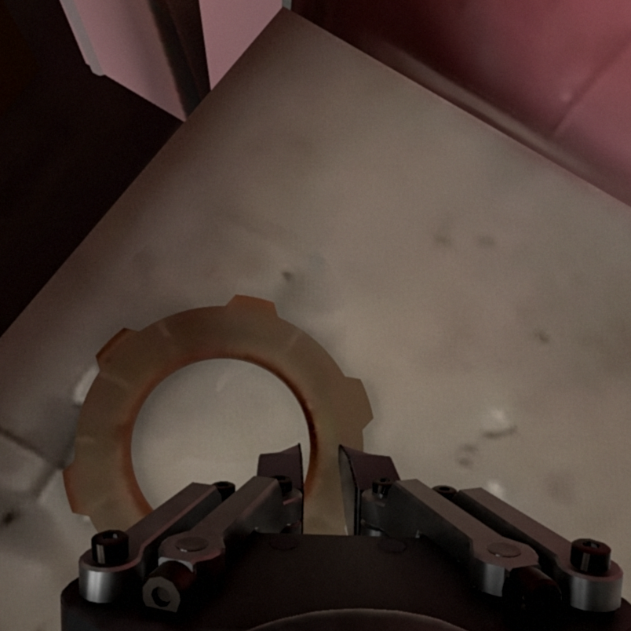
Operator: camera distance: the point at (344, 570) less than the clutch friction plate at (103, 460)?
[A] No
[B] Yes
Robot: [B] Yes
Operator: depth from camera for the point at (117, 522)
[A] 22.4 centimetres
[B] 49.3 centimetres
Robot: [A] 22.4 centimetres
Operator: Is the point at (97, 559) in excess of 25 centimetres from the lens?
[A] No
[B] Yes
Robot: [A] No
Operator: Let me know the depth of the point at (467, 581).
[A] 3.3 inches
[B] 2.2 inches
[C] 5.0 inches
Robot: [C] 5.0 inches
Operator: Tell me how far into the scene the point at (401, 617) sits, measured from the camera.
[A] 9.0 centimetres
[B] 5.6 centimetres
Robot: [A] 9.0 centimetres
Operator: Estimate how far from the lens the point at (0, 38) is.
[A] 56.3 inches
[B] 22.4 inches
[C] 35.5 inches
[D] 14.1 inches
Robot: [D] 14.1 inches
